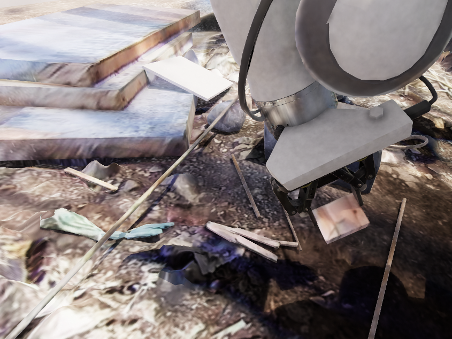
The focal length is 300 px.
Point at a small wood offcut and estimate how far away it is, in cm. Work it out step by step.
Position in the image: (342, 224)
Endpoints: (318, 227), (362, 208)
Size in pixels = sqrt((362 - 318)^2 + (227 - 208)^2) = 48 px
Real size: about 7.1 cm
Distance from the camera = focal length * real size / size in pixels = 300 * 7.1 / 48 = 44.4 cm
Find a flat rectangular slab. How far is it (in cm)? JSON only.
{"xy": [122, 85], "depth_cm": 85.8}
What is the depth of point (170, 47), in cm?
121.1
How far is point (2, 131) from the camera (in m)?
0.742
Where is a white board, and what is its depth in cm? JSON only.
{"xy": [190, 77], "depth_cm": 105.7}
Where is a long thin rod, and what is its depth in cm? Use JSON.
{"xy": [36, 310], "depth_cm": 41.6}
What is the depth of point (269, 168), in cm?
30.1
